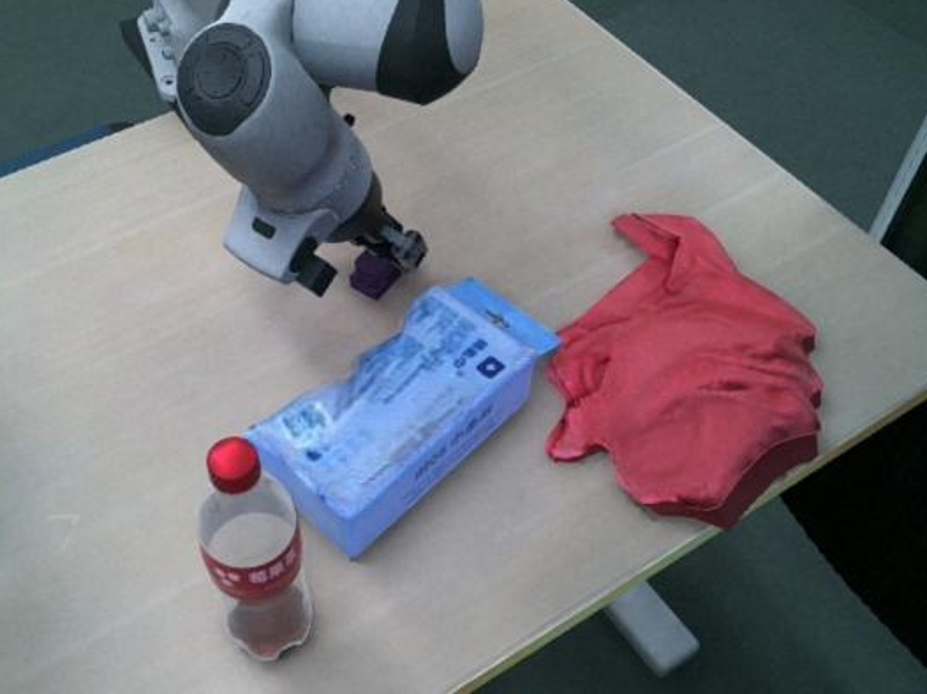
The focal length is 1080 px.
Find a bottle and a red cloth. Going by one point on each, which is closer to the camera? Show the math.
Bottle: pixel (256, 552), depth ≈ 64.9 cm
Red cloth: pixel (716, 346), depth ≈ 87.8 cm
Comparison: 64.9 < 87.8
Closer: bottle
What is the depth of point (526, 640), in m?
0.792
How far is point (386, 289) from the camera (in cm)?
100.5
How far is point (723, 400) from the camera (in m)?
0.845
